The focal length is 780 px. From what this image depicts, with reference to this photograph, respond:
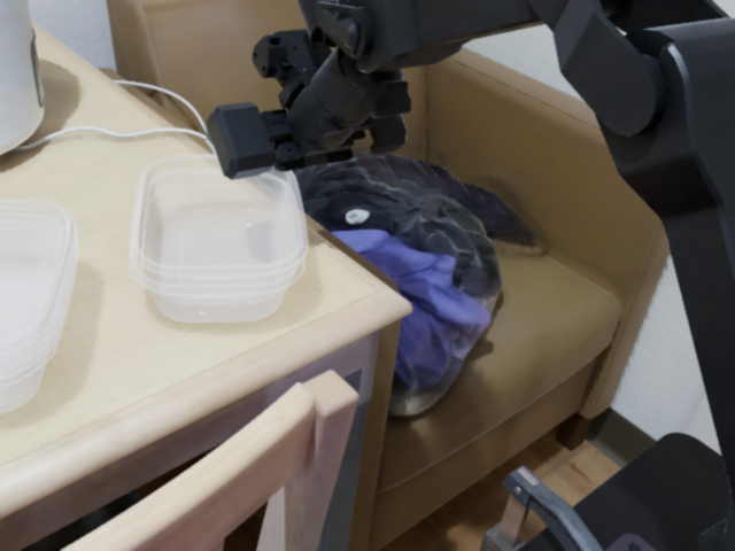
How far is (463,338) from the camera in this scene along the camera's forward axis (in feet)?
3.70

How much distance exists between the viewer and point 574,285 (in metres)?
1.40

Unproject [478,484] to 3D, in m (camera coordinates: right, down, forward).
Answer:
(0.222, 0.420, 1.558)

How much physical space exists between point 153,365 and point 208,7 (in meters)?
0.79

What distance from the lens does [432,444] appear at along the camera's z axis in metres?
1.13

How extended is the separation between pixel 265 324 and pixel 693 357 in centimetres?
100.4

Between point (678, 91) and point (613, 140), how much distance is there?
0.04 metres

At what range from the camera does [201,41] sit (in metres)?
1.24

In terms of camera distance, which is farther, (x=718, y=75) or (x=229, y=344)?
(x=229, y=344)

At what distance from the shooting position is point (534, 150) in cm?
143.9

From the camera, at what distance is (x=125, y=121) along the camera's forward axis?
39.12 inches

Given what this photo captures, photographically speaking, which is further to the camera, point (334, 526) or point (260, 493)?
point (334, 526)

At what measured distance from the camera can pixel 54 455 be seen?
0.56m

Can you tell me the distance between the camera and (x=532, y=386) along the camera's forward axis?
1.26m

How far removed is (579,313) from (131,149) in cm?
78.3

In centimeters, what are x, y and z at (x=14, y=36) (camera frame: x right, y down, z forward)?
(-37.0, -25.1, 81.4)

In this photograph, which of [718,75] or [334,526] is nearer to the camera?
[718,75]
